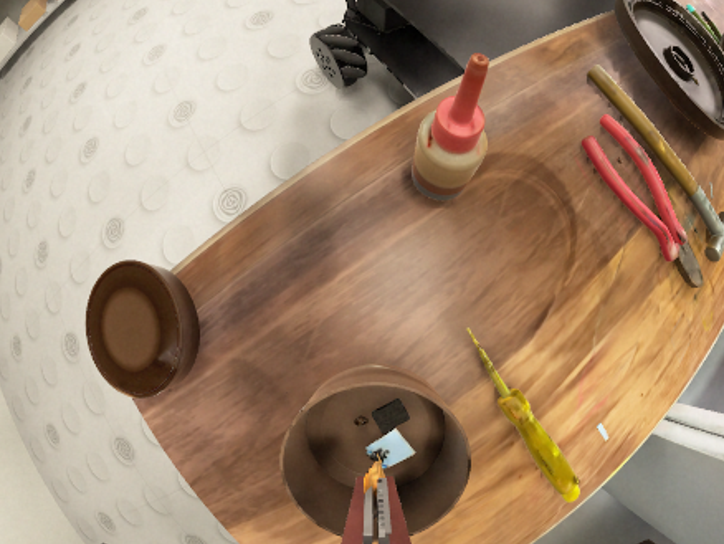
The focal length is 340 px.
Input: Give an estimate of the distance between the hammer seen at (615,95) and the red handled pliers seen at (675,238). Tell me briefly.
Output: About 13.9 cm, straight-line.
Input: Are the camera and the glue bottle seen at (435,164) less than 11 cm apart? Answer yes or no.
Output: No.
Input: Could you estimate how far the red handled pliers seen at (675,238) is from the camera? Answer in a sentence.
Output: I'd say 20.1 cm.
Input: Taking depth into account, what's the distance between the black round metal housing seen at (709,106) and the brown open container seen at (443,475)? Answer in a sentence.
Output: The distance is about 45.5 cm.
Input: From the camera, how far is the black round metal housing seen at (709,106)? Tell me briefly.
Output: Roughly 19.4 cm from the viewpoint.
